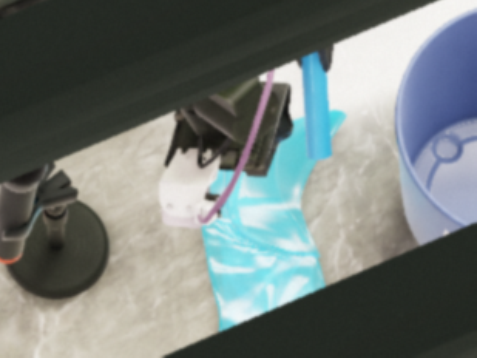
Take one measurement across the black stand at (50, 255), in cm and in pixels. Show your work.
True size ≈ 11.4 cm
Endpoints: (26, 291), (86, 203)
Apparent size = √((86 − 26)² + (291 − 203)²) = 107 px
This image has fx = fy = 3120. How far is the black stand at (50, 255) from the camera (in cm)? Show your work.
Distance = focal length × true size / apparent size = 3120 × 11.4 / 107 = 332.4 cm
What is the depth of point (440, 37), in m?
3.135
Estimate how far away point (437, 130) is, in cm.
334.5
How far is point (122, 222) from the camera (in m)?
3.330
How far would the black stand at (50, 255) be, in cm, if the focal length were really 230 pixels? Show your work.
Distance = focal length × true size / apparent size = 230 × 11.4 / 107 = 24.5 cm
